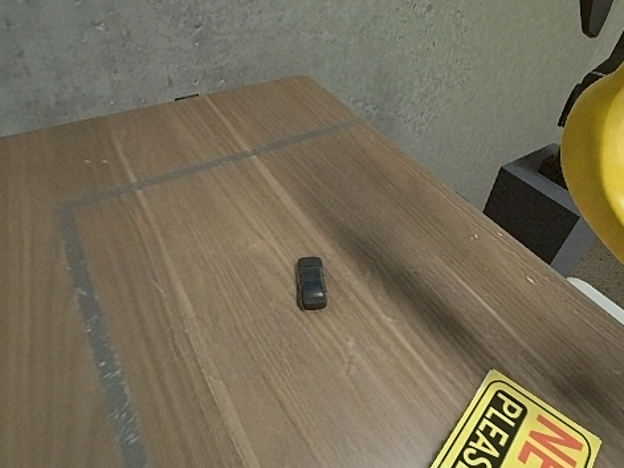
Prompt: Depth reading at the black toy car at x=312, y=287? Measure in millimetres. Digits only.
Response: 421

Prompt: The point at x=448, y=149 is how far from the camera? Measure in millimetres. Digits only.
Response: 1284

Prompt: Please report the distance between the lens and the point at x=522, y=329. Measure in millimetres. Digits only.
Response: 404

Prompt: Is it the point at x=341, y=462 or the point at x=557, y=20 that's closer to the camera?
Response: point at x=341, y=462

Prompt: Along the viewing direction, how far away is the point at x=56, y=406? Measure in millimetres. Digits only.
Response: 356

Prompt: Estimate the distance from the camera to the point at x=578, y=215. Measure in millimetres. Digits only.
Response: 536

Prompt: Say the depth of the point at x=182, y=183. Measure in millimetres. Digits only.
Response: 581

Prompt: How far do you reckon the black toy car at x=312, y=287 is from the point at x=448, y=149? Measure in millimetres. Digits only.
Response: 1025

